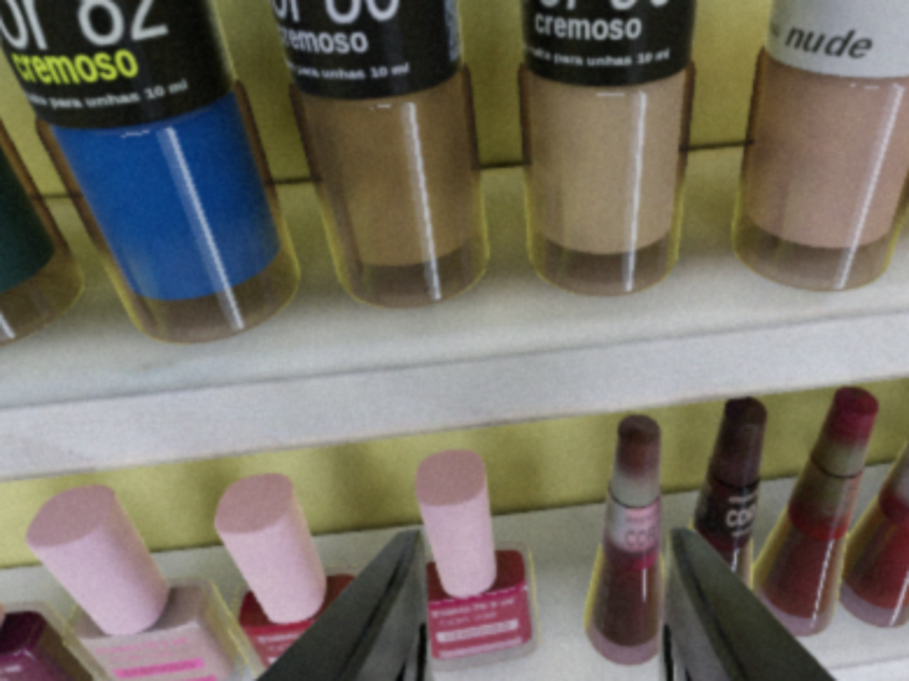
**Question:** How far does the arm still need to advance before the fingertips are even with the brown polish bottle at (x=416, y=239) in millimetres? Number only.
**Answer:** 30

**Question:** How far does the arm still need to advance before the fingertips are even with the surface at (x=78, y=528) in millimetres? Number only.
**Answer:** 47

**Question:** In gripper terms, how much left/right and up/down until the tool tip points at the brown polish bottle at (x=416, y=239) in millimetres? Number only. Count right and down as positive.
**Answer:** -20, -40

**Question:** To grab the surface at (x=78, y=528), do I steer left or right?
**Answer:** left

